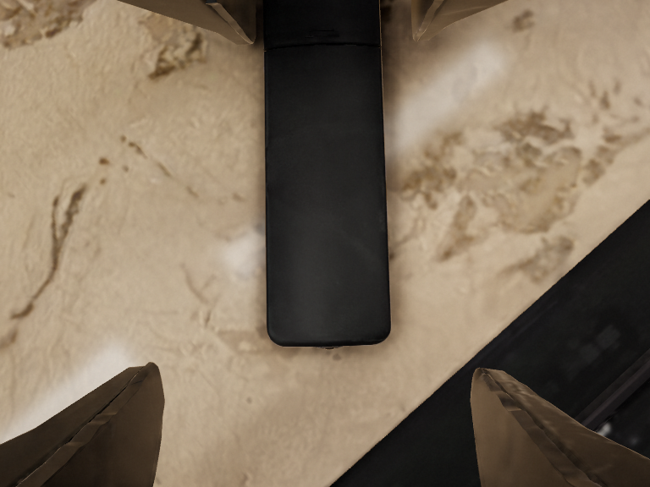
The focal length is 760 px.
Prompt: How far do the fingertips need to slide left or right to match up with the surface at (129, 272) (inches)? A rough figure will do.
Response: left: 2

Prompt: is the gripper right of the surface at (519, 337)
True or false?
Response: false

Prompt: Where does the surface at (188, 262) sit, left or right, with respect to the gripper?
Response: left

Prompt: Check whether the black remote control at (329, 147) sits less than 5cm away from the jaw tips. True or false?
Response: false

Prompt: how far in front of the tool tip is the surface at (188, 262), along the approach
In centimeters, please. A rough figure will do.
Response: 8

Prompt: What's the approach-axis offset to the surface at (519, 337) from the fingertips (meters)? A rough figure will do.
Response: 0.07

